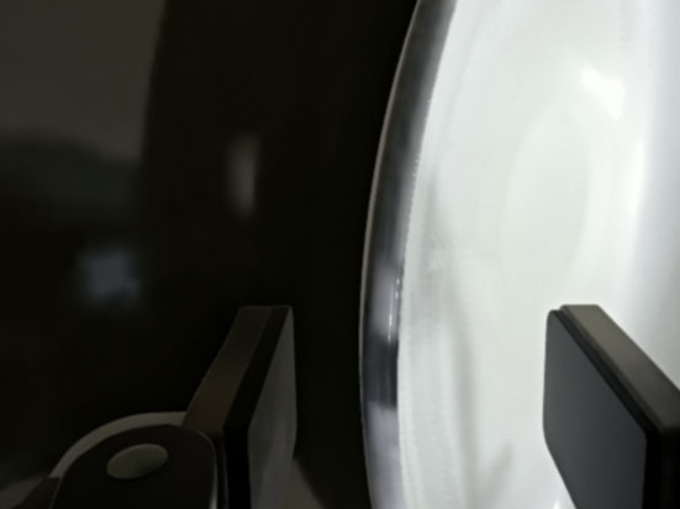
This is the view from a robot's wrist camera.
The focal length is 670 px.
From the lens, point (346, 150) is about 4.5 inches away.
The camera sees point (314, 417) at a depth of 4.8 inches.
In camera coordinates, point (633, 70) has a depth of 7.5 inches.
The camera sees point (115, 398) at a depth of 3.6 inches.
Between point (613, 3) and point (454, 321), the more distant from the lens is point (613, 3).
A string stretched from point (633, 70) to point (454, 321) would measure 4.2 inches.
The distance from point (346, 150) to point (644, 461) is 2.7 inches.
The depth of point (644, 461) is 2.6 inches.
